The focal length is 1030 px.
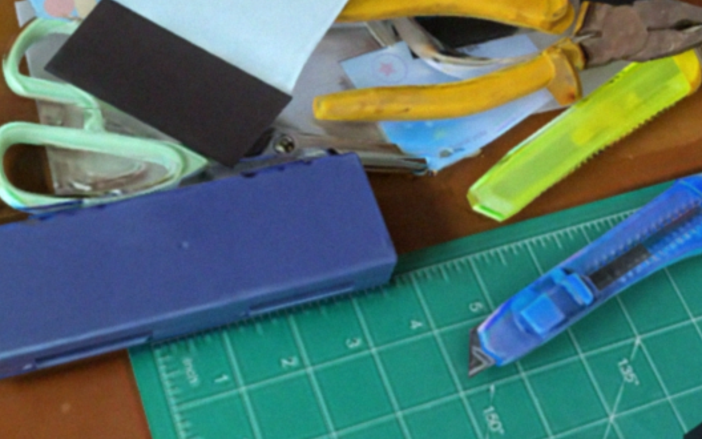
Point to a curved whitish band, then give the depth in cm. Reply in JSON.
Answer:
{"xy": [431, 52], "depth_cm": 43.4}

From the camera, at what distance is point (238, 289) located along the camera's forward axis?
0.362 metres

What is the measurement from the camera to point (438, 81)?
17.39 inches

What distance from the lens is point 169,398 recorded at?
36.1 cm

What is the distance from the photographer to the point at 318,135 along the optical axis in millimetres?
422

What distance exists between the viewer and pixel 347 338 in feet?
1.251

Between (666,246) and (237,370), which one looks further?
(666,246)

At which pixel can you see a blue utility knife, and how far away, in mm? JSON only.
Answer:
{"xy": [665, 228], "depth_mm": 419}

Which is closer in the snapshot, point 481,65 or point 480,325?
point 480,325

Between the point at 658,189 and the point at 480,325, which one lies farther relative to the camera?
the point at 658,189

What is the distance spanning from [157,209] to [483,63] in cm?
15.1

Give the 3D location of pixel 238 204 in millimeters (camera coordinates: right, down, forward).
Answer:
(-42, -6, 378)

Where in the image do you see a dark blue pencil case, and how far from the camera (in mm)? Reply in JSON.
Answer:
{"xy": [323, 222], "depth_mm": 380}

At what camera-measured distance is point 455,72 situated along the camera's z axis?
43.7 centimetres

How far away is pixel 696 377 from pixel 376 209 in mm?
138

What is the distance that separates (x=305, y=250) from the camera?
373mm

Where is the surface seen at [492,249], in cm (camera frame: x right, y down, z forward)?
(5.6, 1.2, 40.9)

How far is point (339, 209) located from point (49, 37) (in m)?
0.147

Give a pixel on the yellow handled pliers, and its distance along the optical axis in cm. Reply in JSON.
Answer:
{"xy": [646, 37], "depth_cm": 44.6}

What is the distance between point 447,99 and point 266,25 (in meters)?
0.079

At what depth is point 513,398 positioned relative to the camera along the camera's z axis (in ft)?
1.247
